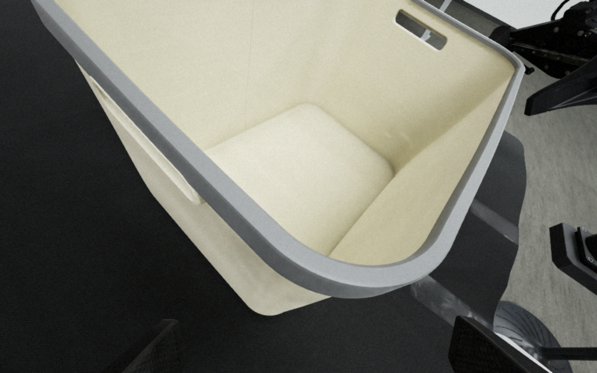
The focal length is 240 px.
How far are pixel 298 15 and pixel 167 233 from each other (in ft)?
0.986

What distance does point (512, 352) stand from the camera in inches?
2.68

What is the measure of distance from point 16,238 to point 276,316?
0.832 feet

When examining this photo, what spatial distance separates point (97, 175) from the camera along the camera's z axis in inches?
10.67

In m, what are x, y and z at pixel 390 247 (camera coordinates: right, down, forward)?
(0.046, 0.030, 0.117)

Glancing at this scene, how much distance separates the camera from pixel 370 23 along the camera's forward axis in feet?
1.071

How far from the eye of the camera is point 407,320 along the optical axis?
27.1 cm

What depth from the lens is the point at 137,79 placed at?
199 millimetres

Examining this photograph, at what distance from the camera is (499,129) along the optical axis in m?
0.134

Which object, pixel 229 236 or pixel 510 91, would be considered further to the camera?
pixel 510 91

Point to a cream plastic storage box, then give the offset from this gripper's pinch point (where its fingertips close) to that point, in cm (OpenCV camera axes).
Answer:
(344, 182), offset (6.3, -6.1, 27.3)

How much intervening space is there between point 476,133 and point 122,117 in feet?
0.718

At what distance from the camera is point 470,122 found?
0.219 metres

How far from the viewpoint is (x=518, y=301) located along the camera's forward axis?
48.75 inches

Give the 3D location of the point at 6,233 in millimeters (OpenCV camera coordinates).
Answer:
(-270, 44, 218)

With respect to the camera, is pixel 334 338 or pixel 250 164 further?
pixel 250 164

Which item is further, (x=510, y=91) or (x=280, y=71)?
(x=280, y=71)

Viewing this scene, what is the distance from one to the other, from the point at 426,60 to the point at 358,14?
0.378 ft
